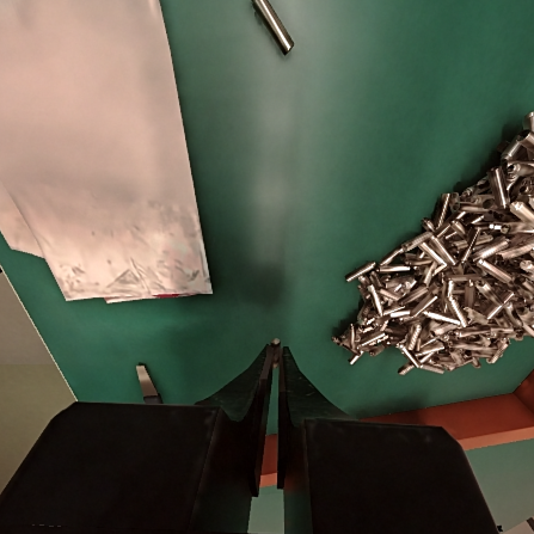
### If the end effector travels 10 cm straight along where it's pointed, does it stop short of the small metal cylinder located at (280, 34)? True or false?
false

### What lateral offset separates the small metal cylinder located at (280, 34) from the gripper's fingertips? Tell me briefly.
Just about 0.1 cm to the right.

